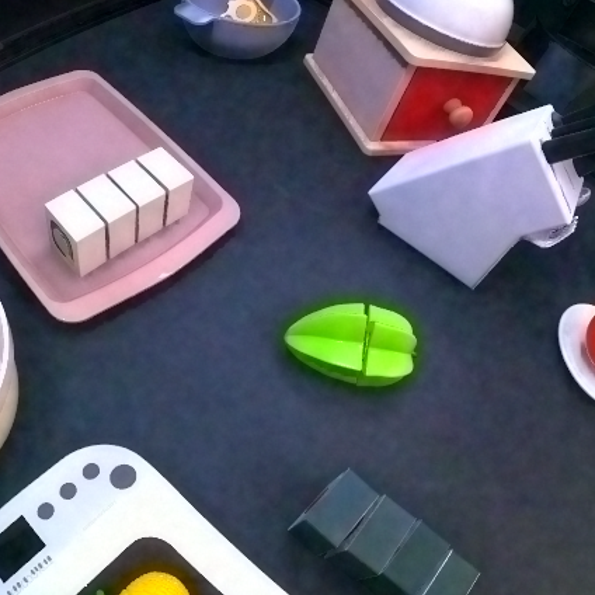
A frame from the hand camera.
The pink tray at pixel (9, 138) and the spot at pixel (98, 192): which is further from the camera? the pink tray at pixel (9, 138)
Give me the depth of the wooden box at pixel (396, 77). ~39.3cm
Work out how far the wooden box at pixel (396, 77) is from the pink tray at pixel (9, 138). ~30.7cm
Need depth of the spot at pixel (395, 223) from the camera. ~38.7cm
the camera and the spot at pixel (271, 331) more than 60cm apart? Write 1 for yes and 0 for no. 0
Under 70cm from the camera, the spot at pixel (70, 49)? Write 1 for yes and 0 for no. 1
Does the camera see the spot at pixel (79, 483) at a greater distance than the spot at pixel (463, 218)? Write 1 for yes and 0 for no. 0
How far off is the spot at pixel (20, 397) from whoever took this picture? ~26.0cm
